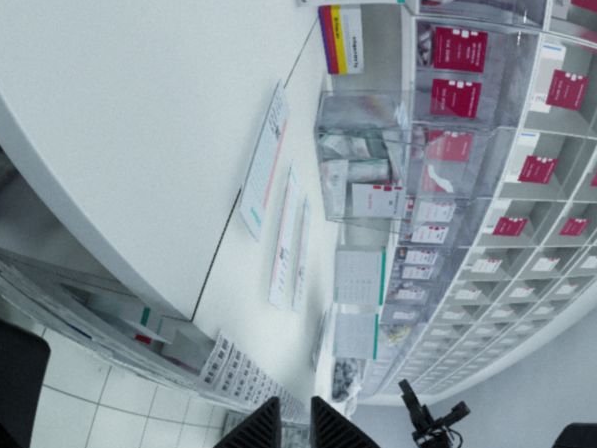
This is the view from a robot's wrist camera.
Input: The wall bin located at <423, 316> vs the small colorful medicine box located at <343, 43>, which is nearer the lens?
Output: The small colorful medicine box.
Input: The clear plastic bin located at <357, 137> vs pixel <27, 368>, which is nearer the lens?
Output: The clear plastic bin located at <357, 137>.
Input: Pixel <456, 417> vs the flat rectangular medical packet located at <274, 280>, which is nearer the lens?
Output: The flat rectangular medical packet located at <274, 280>.
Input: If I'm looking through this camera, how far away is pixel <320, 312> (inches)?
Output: Approx. 21.2 in.
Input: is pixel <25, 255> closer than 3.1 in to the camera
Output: No.
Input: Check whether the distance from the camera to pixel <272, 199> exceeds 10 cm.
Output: Yes.
